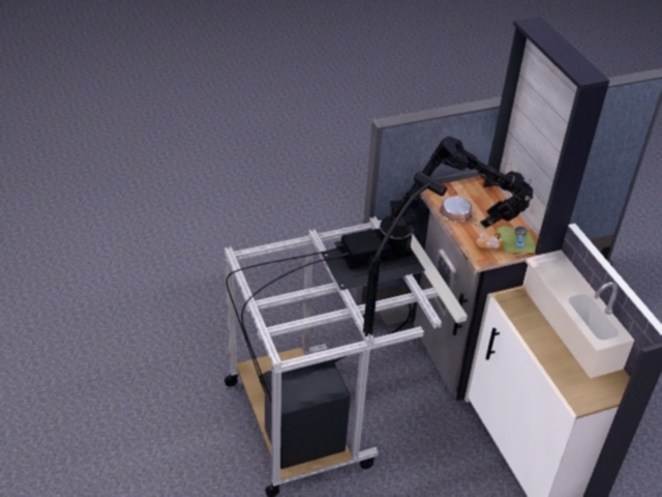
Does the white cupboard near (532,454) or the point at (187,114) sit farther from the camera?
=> the point at (187,114)
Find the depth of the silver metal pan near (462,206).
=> 281 cm
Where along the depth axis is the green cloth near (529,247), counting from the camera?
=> 271 cm
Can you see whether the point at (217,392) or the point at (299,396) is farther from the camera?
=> the point at (217,392)
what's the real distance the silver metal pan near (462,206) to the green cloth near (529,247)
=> 24 cm
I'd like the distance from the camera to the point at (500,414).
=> 283 cm
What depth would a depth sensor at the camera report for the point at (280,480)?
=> 271 cm
